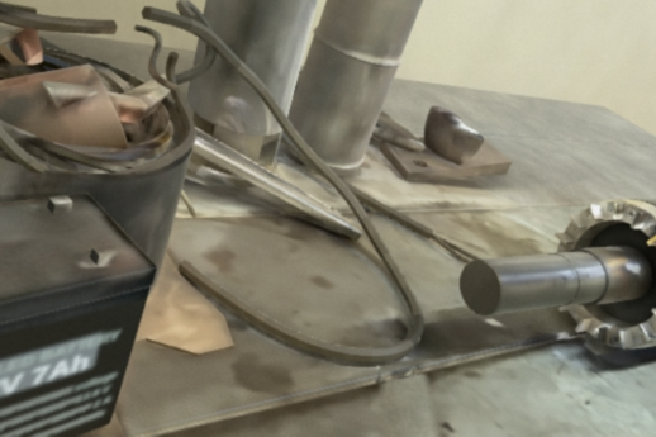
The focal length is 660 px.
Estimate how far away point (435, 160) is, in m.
0.77
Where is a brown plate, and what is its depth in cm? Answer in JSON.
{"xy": [418, 164], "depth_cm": 75.6}
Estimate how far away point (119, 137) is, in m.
0.37
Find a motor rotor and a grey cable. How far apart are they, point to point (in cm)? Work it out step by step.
Motor rotor: pixel (650, 286), depth ≈ 53.1 cm
Grey cable: pixel (196, 25), depth ≈ 42.6 cm
Difference across the image ≈ 38.9 cm
Depth difference = 53.1 - 42.6 = 10.5 cm
Straight-line distance = √(difference across the image² + depth difference²) = √(38.9² + 10.5²) = 40.3 cm
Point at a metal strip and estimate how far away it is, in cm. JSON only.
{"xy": [309, 207], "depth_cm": 54.9}
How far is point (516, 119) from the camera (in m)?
1.10
